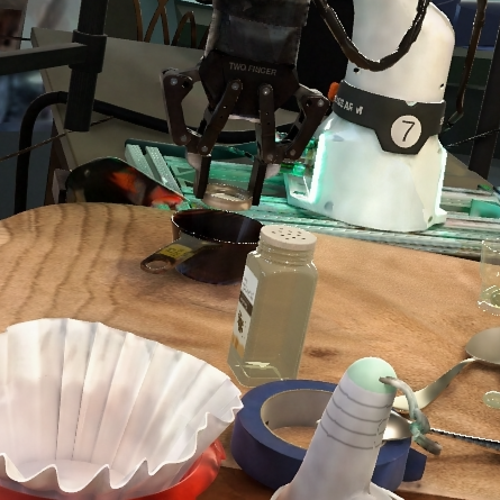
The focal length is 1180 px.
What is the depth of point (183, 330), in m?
0.86
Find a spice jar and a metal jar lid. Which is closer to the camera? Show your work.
Spice jar: pixel (281, 326), depth ≈ 78.6 cm
Metal jar lid: pixel (216, 194), depth ≈ 99.1 cm
Compare the depths: 78.6 < 99.1
Closer: spice jar
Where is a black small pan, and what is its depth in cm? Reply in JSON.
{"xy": [208, 255], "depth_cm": 95.0}
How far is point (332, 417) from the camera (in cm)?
55.8
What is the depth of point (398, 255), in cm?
115.4
